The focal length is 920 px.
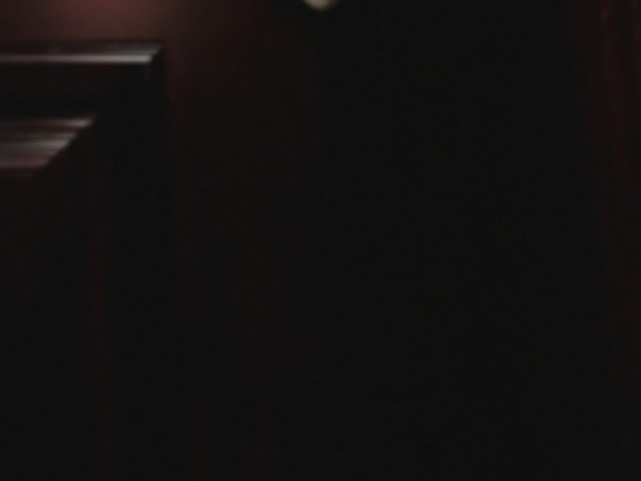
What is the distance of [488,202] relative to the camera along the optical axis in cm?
32.9

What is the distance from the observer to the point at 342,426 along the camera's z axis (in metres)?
0.399

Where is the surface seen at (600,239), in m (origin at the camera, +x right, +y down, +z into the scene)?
(0.091, -0.001, 0.293)

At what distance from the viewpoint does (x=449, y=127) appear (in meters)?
0.360

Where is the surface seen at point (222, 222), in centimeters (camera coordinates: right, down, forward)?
(-4.0, -0.8, 39.1)

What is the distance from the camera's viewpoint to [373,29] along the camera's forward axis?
41.2 cm

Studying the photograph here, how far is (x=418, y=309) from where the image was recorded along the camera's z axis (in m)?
0.398

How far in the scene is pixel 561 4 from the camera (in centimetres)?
29.5

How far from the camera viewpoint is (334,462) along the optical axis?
398 millimetres

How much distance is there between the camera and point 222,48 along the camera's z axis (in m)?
0.395

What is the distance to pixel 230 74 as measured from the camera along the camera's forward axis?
39.5 cm

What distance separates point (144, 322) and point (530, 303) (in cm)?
16.4

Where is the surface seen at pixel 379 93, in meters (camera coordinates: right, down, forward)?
(0.027, -0.066, 0.411)
